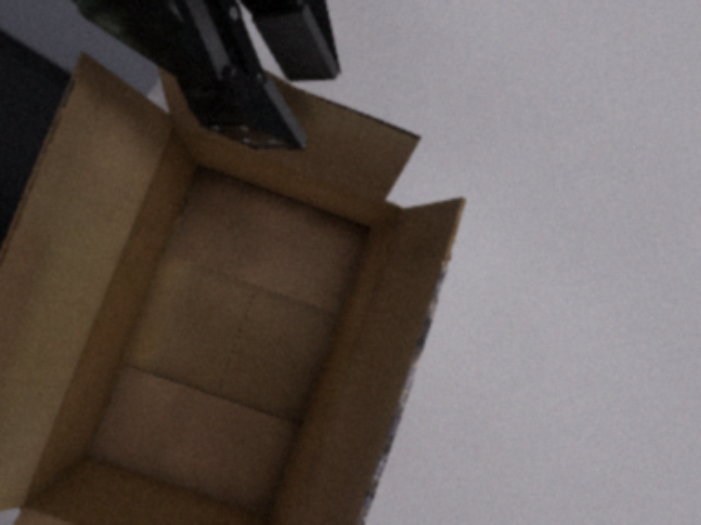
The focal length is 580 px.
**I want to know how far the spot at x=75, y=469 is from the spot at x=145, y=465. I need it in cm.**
4.7

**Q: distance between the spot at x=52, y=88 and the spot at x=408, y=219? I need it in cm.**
87.9

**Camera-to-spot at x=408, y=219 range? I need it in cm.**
31.2

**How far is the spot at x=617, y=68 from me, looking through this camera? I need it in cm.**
45.6

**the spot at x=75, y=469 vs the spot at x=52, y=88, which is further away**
spot at x=52, y=88

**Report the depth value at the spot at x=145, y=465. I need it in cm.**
39.6

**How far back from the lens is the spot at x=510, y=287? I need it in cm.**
43.6

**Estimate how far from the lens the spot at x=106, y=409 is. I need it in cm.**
39.8

